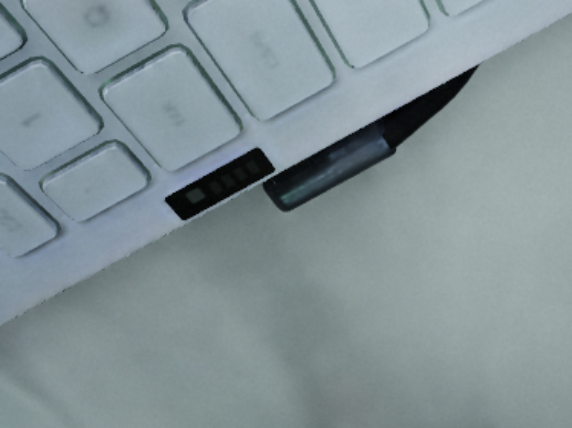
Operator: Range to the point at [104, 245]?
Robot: 14.9 cm.
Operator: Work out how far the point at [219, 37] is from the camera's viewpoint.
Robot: 12.5 cm.
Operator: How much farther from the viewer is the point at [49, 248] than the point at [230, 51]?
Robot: 2.0 cm.
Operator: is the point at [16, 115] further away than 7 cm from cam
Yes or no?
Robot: Yes.
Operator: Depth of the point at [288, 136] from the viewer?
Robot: 14.1 cm.
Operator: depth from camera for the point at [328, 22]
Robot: 12.7 cm.
